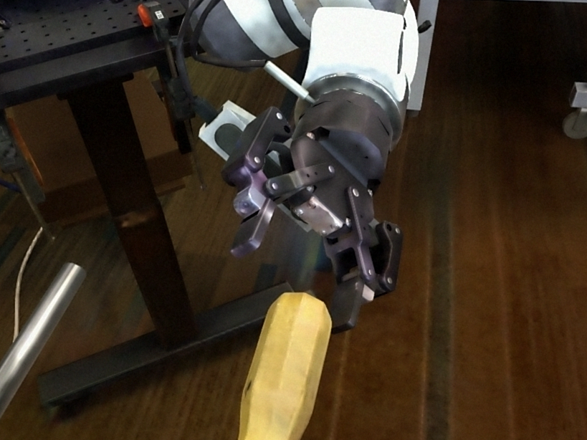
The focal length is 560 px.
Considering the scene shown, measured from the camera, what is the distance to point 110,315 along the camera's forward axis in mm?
1318

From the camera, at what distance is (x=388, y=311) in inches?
51.55

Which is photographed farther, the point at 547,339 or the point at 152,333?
the point at 547,339

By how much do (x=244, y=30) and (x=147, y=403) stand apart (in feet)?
3.016

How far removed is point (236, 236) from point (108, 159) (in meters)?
0.525

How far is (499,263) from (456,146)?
0.462 metres

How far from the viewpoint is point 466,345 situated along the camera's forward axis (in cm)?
124.2

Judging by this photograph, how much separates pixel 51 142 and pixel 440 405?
1.056 meters

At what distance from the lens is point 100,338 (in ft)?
4.177

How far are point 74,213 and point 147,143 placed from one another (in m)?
0.234

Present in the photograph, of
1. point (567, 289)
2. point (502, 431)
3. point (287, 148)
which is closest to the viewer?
point (287, 148)

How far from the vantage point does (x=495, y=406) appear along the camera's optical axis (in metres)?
1.142

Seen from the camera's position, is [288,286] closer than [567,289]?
Yes

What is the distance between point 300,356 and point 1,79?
516 mm

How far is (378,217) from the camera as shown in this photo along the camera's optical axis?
1.524m

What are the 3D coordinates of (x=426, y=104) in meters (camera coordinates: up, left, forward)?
(0.381, -0.438, 1.882)

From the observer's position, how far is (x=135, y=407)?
1152 mm

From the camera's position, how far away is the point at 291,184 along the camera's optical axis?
13.80 inches

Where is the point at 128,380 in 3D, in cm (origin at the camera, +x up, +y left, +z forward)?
(-35.1, 36.2, 119.7)

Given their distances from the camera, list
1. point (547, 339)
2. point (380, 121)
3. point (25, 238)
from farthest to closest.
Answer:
1. point (25, 238)
2. point (547, 339)
3. point (380, 121)

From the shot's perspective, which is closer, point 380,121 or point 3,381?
point 3,381

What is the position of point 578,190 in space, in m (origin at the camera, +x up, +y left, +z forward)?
(0.081, -0.780, 1.576)

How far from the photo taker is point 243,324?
1.181 m
